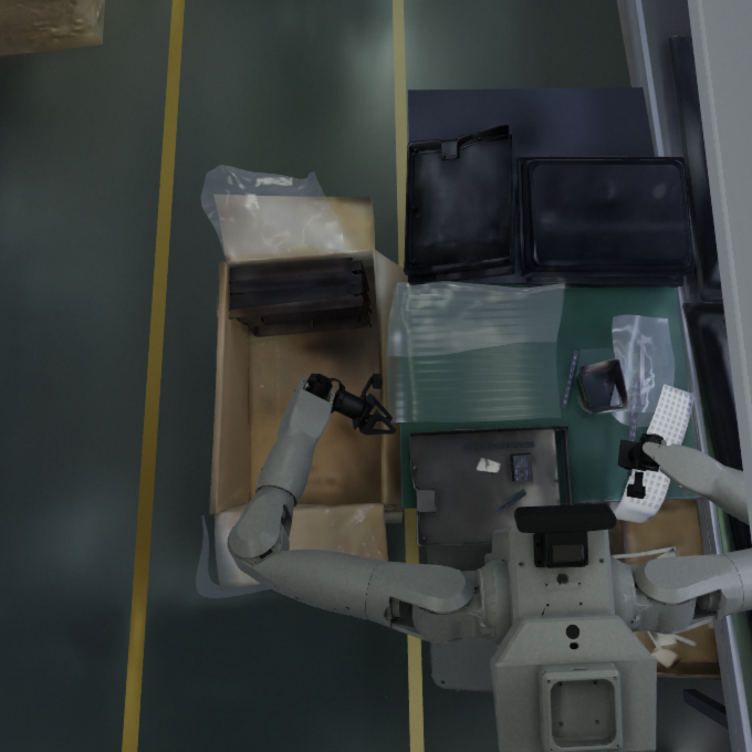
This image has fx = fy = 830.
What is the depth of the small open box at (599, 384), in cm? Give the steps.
Actual size ~ 14.0 cm
Endpoints: (596, 362), (605, 413)
Apparent size = sqrt((605 - 596)**2 + (413 - 362)**2) = 52 px
Distance from the camera = focal length * actual size / apparent size = 830 * 14.0 / 52 = 223.5 cm
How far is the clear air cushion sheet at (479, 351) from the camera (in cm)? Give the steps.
Actual size ~ 47.4 cm
Endpoints: (386, 351), (556, 351)
Apparent size = 556 - 386 = 170 px
Distance from the camera = focal length * actual size / apparent size = 830 * 47.4 / 170 = 231.4 cm
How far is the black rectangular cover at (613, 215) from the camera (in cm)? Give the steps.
Actual size ~ 46.9 cm
Endpoints: (518, 216), (689, 215)
Apparent size = sqrt((689 - 518)**2 + (216 - 215)**2) = 171 px
Distance from the camera = focal length * actual size / apparent size = 830 * 46.9 / 171 = 227.6 cm
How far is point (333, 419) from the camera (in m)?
2.658
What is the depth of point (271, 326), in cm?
273.6
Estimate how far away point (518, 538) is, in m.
1.517
